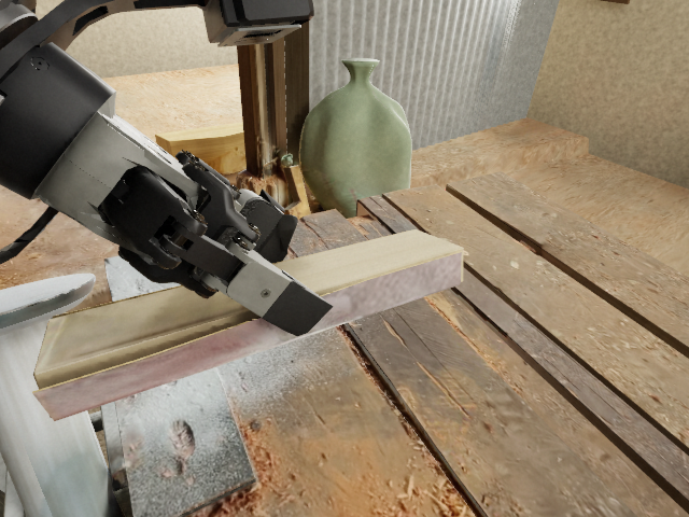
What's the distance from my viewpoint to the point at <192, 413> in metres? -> That's 0.428 m.
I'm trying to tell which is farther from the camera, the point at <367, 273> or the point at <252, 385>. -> The point at <252, 385> is the farther one.
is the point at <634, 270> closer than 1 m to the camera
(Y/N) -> Y
